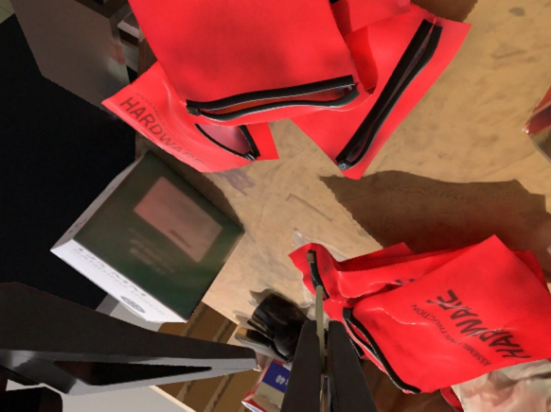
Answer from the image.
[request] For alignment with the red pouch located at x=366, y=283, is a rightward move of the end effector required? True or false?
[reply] true
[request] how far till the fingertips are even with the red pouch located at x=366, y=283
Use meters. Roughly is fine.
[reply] 0.17 meters
